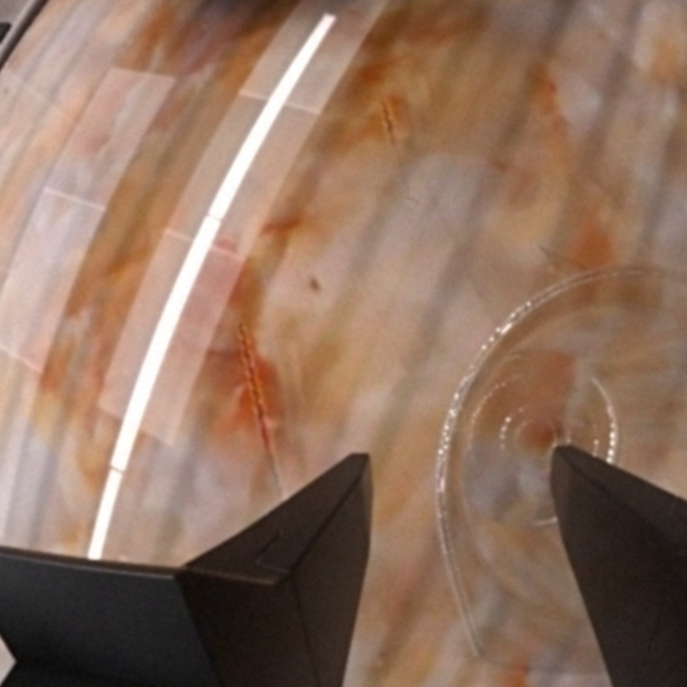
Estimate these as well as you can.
Q: Say which is nearer to the lens: the point at <28, 180> or the point at <434, 146>.
A: The nearer one is the point at <434, 146>.
Q: Compute the depth of the point at <447, 40> in camera coordinates.
A: Estimated at 24.1 centimeters.
Q: What's the distance between the point at <447, 40> and the point at <533, 119>?
A: It comes to 6.5 centimeters.
Q: Which of the two, the point at <92, 7> or the point at <533, 119>, is further from the camera?
A: That's the point at <92, 7>.
